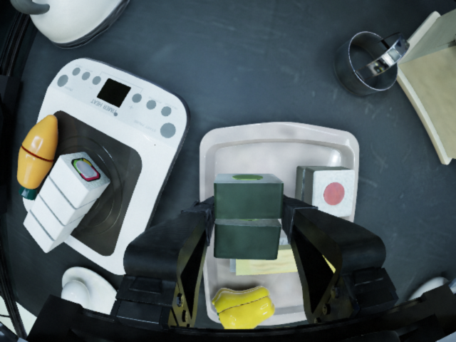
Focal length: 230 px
<question>How far apart sideways are the gripper tips and the round metal kitchenware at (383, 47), and in what direction?</question>
<answer>Right by 13.5 centimeters.</answer>
<question>Estimate how much forward motion is left before the fingertips draw even with the round metal kitchenware.</question>
<answer>8.3 centimeters.</answer>
<question>In the gripper frame, how far must I translate up or down so I'm aligned with the round metal kitchenware?</question>
<answer>Up by 11.2 centimeters.</answer>
